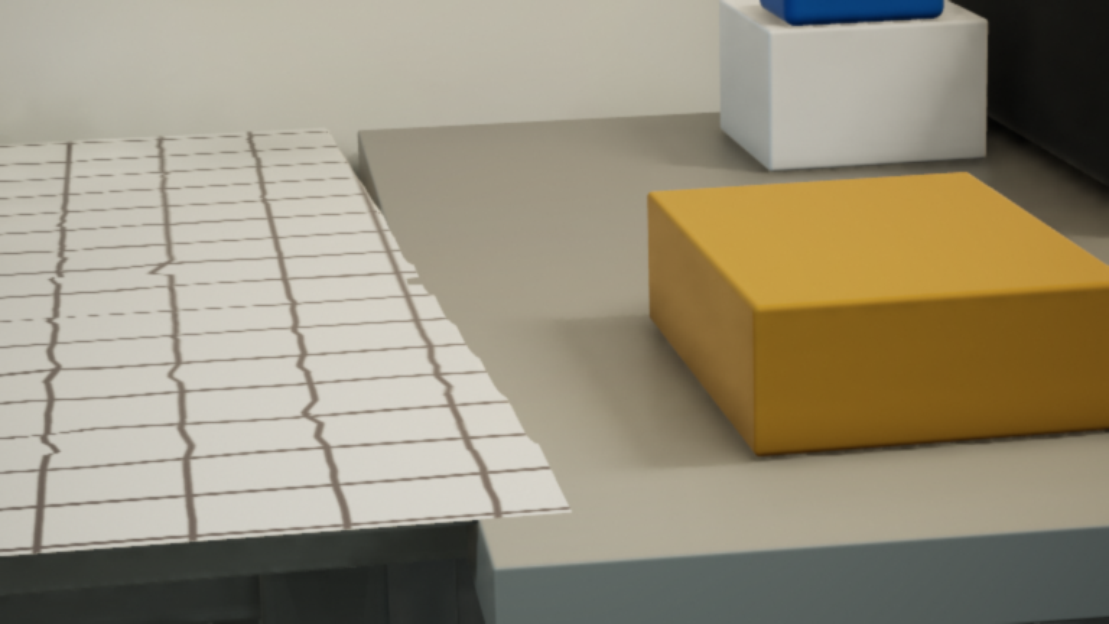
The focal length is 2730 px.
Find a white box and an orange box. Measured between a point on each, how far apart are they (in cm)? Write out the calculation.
White box: at (942, 58), depth ≈ 132.8 cm
Orange box: at (1024, 344), depth ≈ 90.7 cm
Difference across the image ≈ 13.8 cm
Depth difference = 132.8 − 90.7 = 42.1 cm
Distance = √(difference across the image² + depth difference²) = √(13.8² + 42.1²) = 44.3 cm
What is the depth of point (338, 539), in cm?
89.1
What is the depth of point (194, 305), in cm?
111.5
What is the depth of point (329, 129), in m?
1.47
